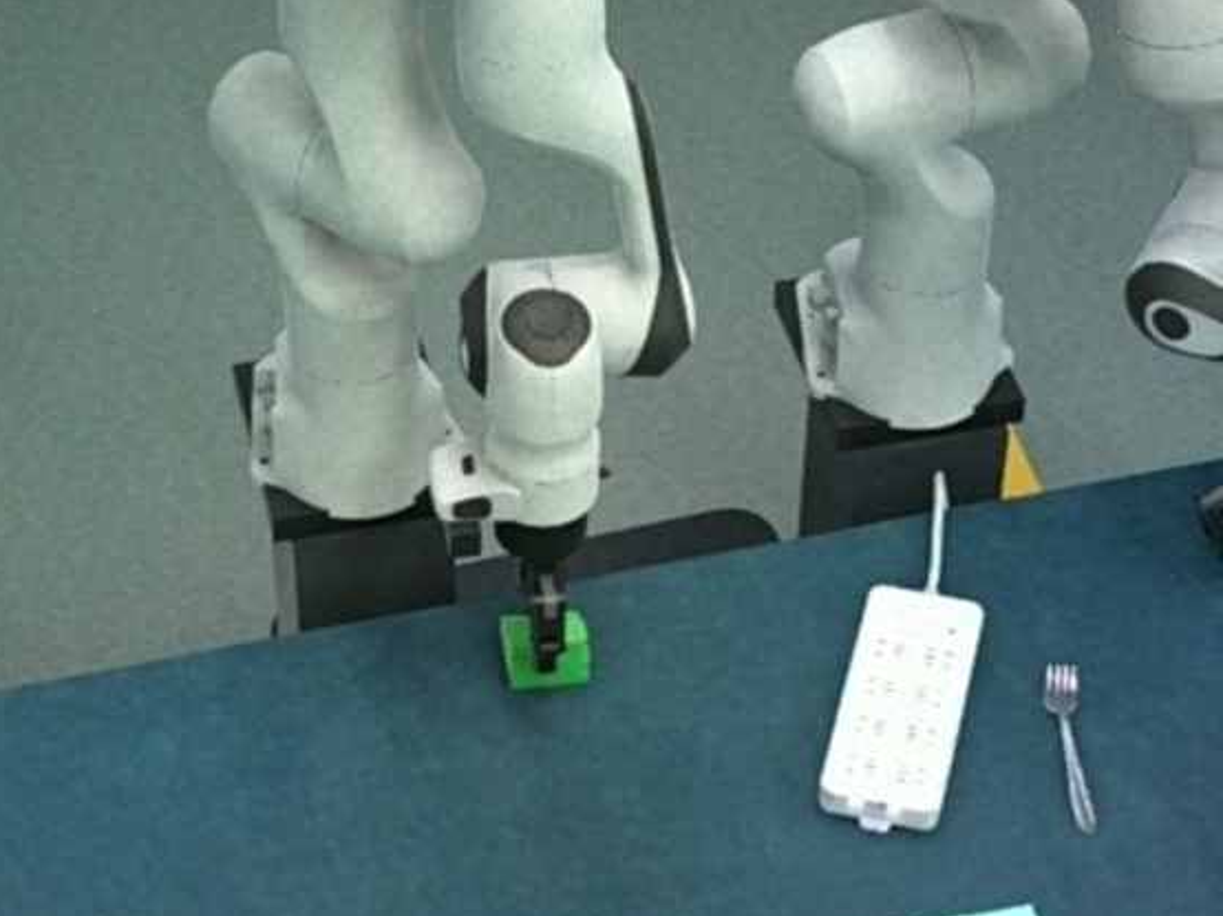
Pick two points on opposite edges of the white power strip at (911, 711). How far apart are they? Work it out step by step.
True size: about 9.6 cm
Endpoints: (843, 694), (959, 723)
Size in the image = sqrt((959 - 843)^2 + (723 - 694)^2) = 120 px
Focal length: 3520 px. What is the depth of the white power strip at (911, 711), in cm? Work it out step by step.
Distance from the camera = focal length * true size / size in the image = 3520 * 9.6 / 120 = 281.6 cm
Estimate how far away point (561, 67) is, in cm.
256.0
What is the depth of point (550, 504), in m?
2.71
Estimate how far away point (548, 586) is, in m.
2.77
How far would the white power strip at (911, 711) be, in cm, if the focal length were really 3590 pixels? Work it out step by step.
Distance from the camera = focal length * true size / size in the image = 3590 * 9.6 / 120 = 287.2 cm
